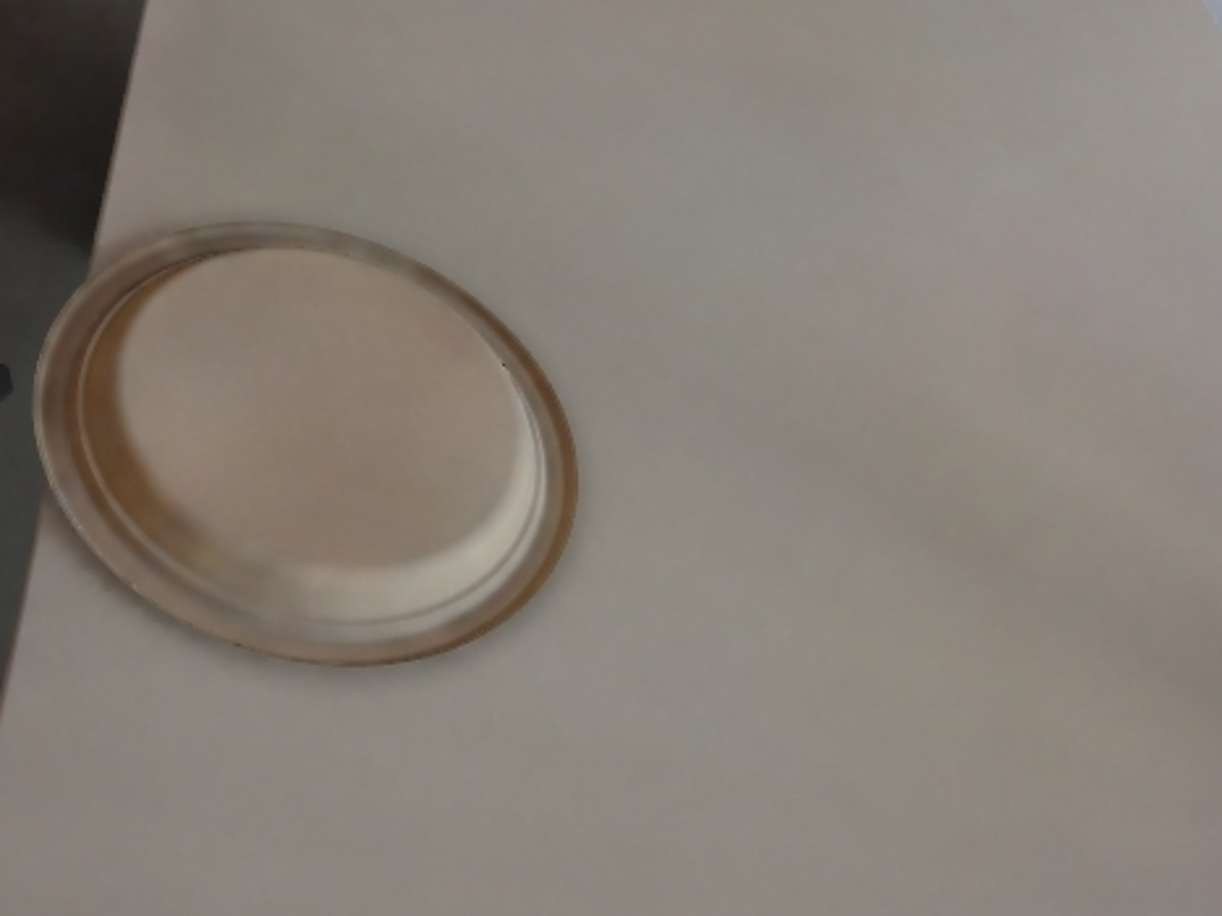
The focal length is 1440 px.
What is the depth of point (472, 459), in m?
0.589
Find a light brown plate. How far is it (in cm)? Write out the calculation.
Position in the image: (291, 519)
Endpoints: (55, 319), (554, 569)
Size in the image = √((554 - 55)² + (569 - 319)²) = 558 px
Actual size ≈ 22.9 cm
Depth = focal length × actual size / size in the image = 1440 × 22.9 / 558 = 59.1 cm
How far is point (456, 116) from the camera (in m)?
0.767
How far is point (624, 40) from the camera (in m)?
0.862
